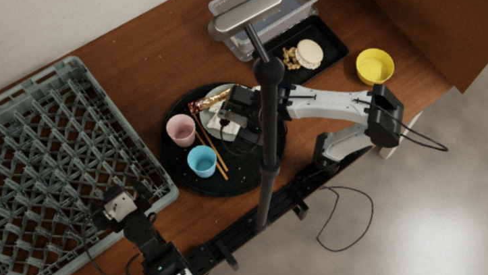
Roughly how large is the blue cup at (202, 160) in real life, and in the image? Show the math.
True size ≈ 8.7 cm
Opposite edges: (202, 145), (202, 176)
Size in the image = 176 − 145 = 31 px
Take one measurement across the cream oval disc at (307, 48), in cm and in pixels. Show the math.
True size ≈ 9.1 cm
Opposite edges: (300, 41), (320, 61)
Size in the image = √((320 − 300)² + (61 − 41)²) = 28 px
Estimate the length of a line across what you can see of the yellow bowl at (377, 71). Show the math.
True size ≈ 11.9 cm
Opposite edges: (356, 67), (394, 67)
Size in the image = 394 − 356 = 38 px
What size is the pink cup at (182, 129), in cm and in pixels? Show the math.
True size ≈ 9.0 cm
Opposite edges: (171, 118), (193, 141)
Size in the image = √((193 − 171)² + (141 − 118)²) = 32 px
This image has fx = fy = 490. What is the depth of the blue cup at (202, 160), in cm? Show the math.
Distance = focal length × true size ÷ size in the image = 490 × 8.7 ÷ 31 = 137.5 cm
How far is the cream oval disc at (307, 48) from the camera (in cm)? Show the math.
Distance = focal length × true size ÷ size in the image = 490 × 9.1 ÷ 28 = 159.2 cm
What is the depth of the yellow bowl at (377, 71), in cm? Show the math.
Distance = focal length × true size ÷ size in the image = 490 × 11.9 ÷ 38 = 153.4 cm
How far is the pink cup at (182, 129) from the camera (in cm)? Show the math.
Distance = focal length × true size ÷ size in the image = 490 × 9.0 ÷ 32 = 137.8 cm
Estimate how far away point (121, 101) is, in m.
1.442
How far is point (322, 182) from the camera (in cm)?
137.8
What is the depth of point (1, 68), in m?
1.360
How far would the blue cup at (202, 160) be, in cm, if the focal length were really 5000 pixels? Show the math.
Distance = focal length × true size ÷ size in the image = 5000 × 8.7 ÷ 31 = 1403.2 cm
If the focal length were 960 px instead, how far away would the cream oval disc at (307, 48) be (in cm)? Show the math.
Distance = focal length × true size ÷ size in the image = 960 × 9.1 ÷ 28 = 312.0 cm
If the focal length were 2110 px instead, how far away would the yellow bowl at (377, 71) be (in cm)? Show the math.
Distance = focal length × true size ÷ size in the image = 2110 × 11.9 ÷ 38 = 660.8 cm
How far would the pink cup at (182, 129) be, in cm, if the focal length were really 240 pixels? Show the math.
Distance = focal length × true size ÷ size in the image = 240 × 9.0 ÷ 32 = 67.5 cm
